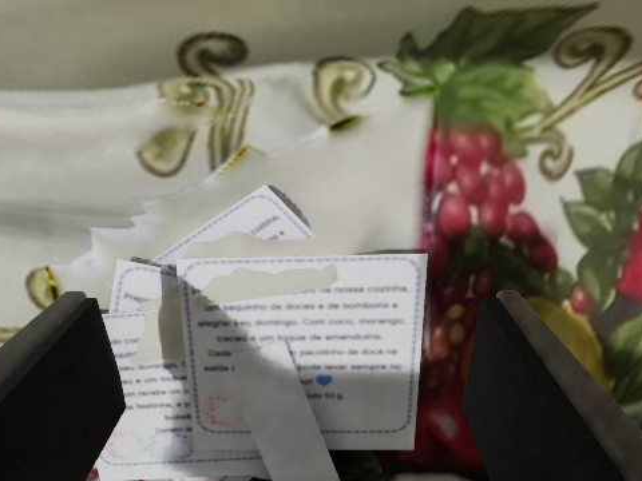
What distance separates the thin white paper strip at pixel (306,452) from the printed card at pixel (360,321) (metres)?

Estimated: 0.041 m.

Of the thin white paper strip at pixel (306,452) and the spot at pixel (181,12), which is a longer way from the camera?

Probably the thin white paper strip at pixel (306,452).

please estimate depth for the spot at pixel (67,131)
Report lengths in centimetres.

Depth: 9.6 cm.

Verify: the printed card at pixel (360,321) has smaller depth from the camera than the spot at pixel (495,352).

No

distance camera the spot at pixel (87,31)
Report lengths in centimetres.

Somewhere near 7.7 cm.

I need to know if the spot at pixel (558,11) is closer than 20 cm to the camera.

Yes

